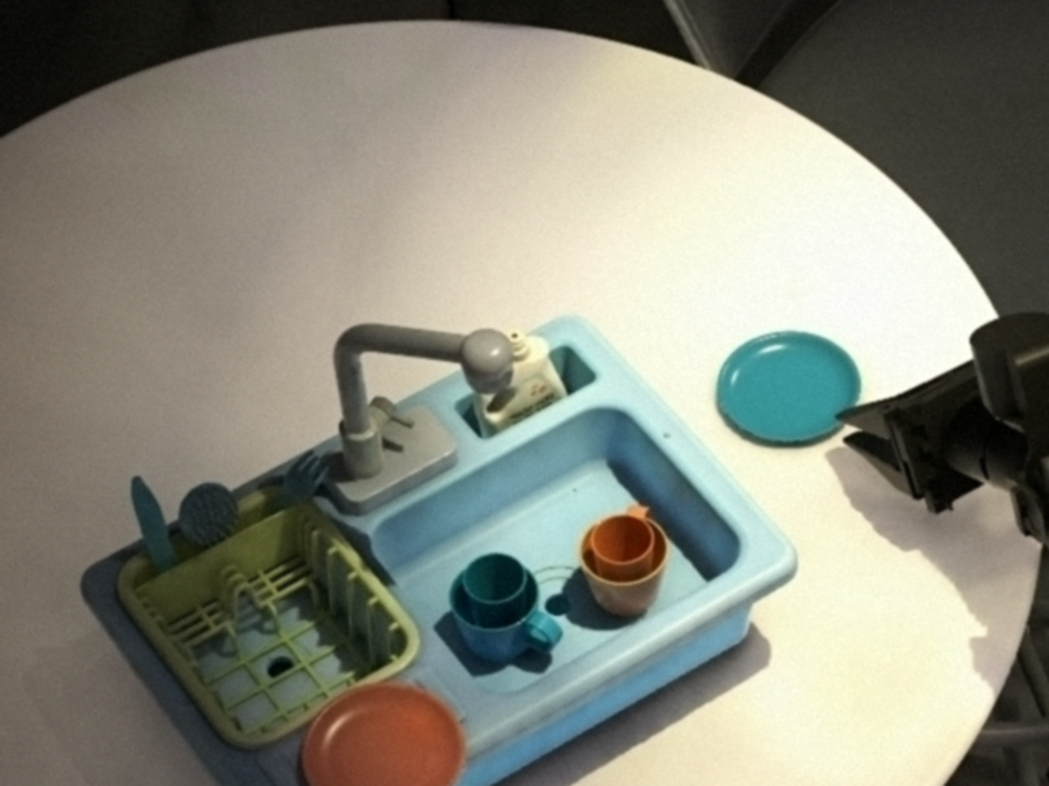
<question>From the camera, how far is the blue toy fork?</question>
<answer>7.7 feet.</answer>
